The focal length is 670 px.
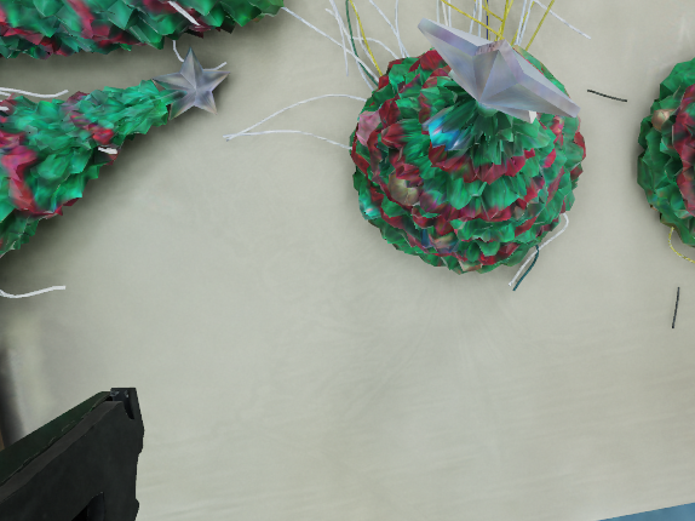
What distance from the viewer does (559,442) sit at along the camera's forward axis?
0.31 m

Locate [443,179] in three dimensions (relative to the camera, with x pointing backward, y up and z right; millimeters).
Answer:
(-199, 25, 30)

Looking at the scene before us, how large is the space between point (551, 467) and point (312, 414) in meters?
0.11

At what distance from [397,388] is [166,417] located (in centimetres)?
10.9

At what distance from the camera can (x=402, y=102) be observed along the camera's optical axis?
0.20 metres

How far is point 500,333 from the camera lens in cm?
30.7

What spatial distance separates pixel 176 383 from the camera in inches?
12.91

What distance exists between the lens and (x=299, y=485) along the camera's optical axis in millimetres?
322

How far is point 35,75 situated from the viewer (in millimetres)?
331

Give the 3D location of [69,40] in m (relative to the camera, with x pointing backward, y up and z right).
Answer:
(-0.298, 0.099, -0.121)

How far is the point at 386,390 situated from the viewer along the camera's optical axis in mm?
315

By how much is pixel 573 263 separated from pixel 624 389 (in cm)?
6.1

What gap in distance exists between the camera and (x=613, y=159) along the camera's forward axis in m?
0.30

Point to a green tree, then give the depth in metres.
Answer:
(446,154), 0.168 metres

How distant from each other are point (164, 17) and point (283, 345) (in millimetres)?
155
